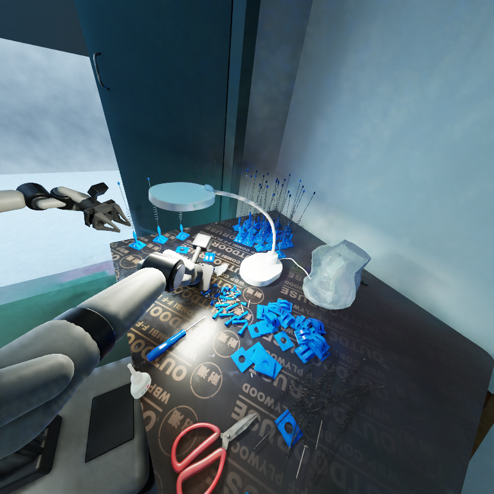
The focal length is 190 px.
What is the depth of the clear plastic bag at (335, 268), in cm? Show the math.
Actual size ≈ 22.0 cm
Edge pixels: (320, 306), (347, 240)
Apparent size = √((347 - 320)² + (306 - 240)²) = 71 px
Distance from the camera = focal length × actual size / apparent size = 190 × 22.0 / 71 = 58.9 cm
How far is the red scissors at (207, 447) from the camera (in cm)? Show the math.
Actual size ≈ 8.2 cm
Edge pixels: (180, 432), (225, 458)
Apparent size = √((225 - 180)² + (458 - 432)²) = 52 px
Distance from the camera = focal length × actual size / apparent size = 190 × 8.2 / 52 = 30.0 cm
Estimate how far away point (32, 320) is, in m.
1.192
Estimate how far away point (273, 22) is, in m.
0.649
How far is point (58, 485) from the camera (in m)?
0.612
